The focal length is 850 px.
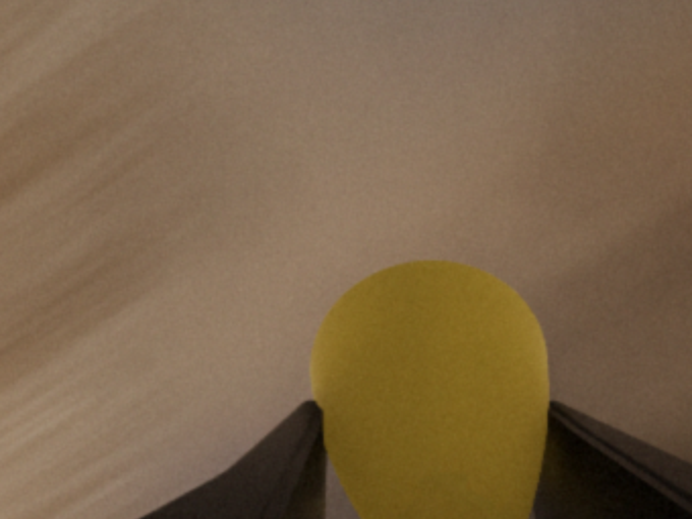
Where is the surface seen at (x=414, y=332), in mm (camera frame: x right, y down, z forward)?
(8, 9, 98)

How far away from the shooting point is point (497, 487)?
0.275 feet

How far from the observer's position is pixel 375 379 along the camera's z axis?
95mm

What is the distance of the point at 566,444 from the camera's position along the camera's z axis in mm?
93

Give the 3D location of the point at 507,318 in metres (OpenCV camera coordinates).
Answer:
(0.020, 0.007, 0.104)

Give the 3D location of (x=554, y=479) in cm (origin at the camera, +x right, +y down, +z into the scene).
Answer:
(2.5, 2.6, 9.8)

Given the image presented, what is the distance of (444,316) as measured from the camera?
0.100 meters

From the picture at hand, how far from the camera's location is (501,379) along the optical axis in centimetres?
9.4

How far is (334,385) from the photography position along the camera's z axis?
3.97 inches

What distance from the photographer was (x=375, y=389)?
94mm

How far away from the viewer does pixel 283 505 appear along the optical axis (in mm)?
63

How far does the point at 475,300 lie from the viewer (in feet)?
0.340

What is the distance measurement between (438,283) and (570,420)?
0.023 metres
